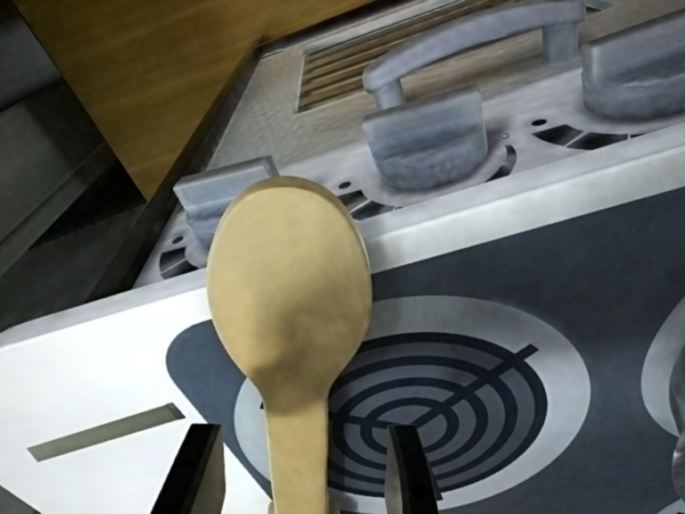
The surface at (253, 135) and the surface at (667, 58): which of them is farther from the lens? Answer in a sentence.
=> The more distant is the surface at (253, 135).
Out of the wooden spoon at (273, 272) and the stove knob at (617, 70), which is closer in? Tell me briefly.
=> Looks like the wooden spoon.
How far back from the lens is the surface at (155, 506), in centimeters? Answer in a sentence.
=> I'd estimate 8.3 centimetres.
Give an estimate of the distance between the wooden spoon at (273, 272) and the stove knob at (617, 70). (Unit: centimeters) Tell me briefly.
=> ~12.3 centimetres
For this image, determine the depth of the surface at (301, 226). (Unit: centimeters) Tell me briefly.
=> Close to 9.9 centimetres.
What's the as-the-crow-flies distance from the surface at (253, 135) to the surface at (622, 73), in centimeters? Tell me briefly.
=> Approximately 18.7 centimetres.
Estimate depth: the surface at (622, 73). (Unit: centimeters) Tell me briefly.
=> About 14.2 centimetres from the camera.
